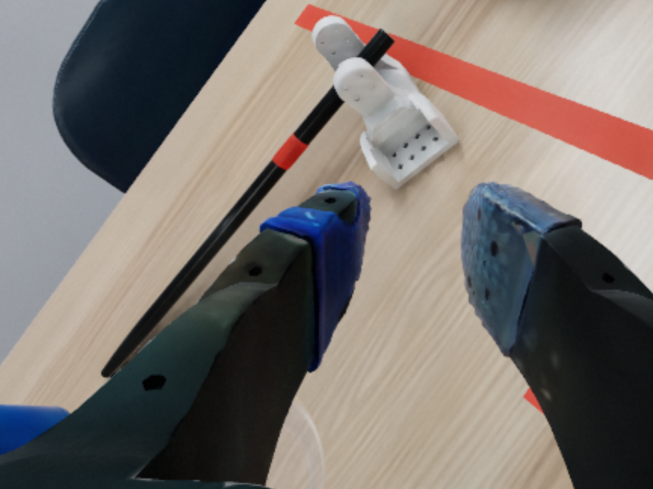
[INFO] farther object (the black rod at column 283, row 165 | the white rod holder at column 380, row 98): the black rod
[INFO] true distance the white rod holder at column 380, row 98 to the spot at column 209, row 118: 9 inches
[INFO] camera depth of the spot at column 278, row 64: 17 inches
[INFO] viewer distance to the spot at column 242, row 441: 3 inches
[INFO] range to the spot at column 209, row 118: 19 inches
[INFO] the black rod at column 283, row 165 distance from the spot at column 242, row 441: 11 inches
